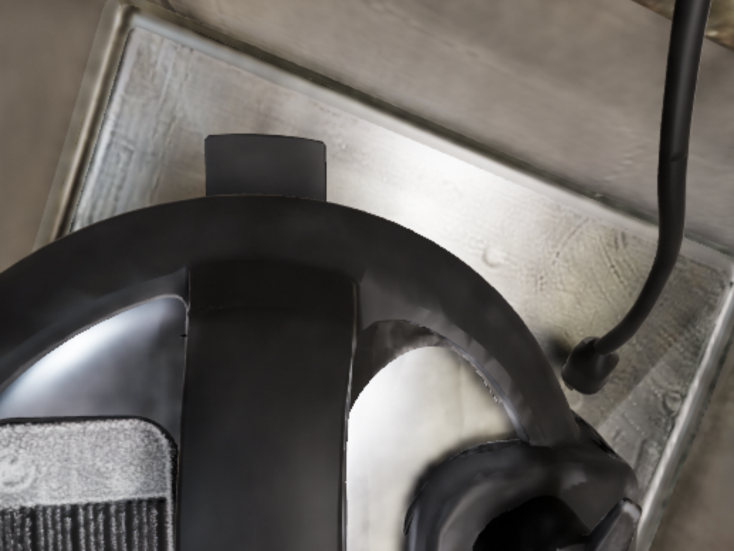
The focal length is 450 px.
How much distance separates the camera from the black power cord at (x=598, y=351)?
23.1 centimetres

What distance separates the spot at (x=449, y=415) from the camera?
12.8 centimetres

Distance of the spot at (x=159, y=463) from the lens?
10.7 centimetres

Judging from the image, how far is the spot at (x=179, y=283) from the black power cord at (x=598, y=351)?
20.8 centimetres

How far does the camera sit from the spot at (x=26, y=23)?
16.7 centimetres

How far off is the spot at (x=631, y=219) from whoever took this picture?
27.5 centimetres

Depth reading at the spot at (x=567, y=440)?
14.4 centimetres

